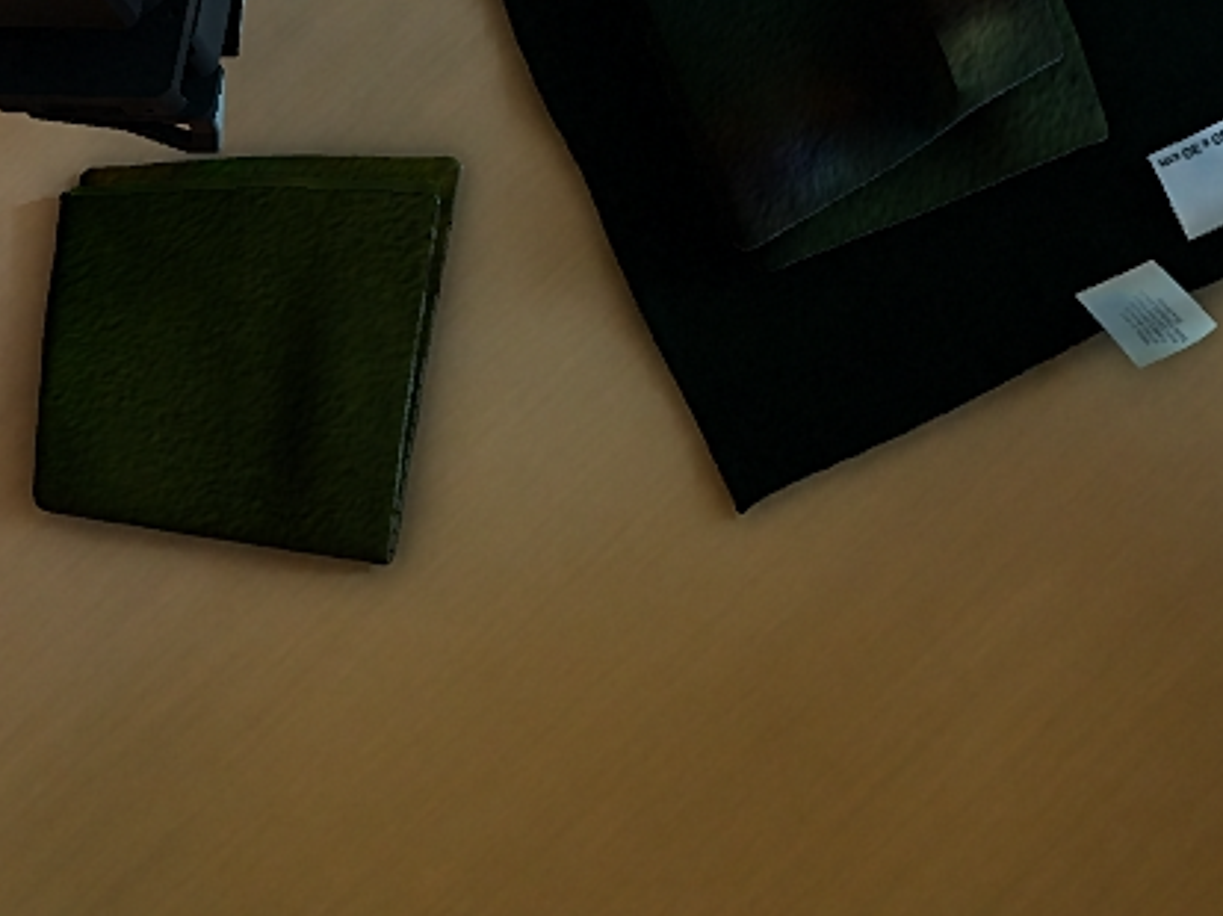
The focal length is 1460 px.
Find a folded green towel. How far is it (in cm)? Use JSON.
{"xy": [246, 332], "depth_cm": 59.6}
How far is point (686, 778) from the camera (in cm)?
57.8
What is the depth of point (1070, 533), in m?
0.580
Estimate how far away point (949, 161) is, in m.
0.581
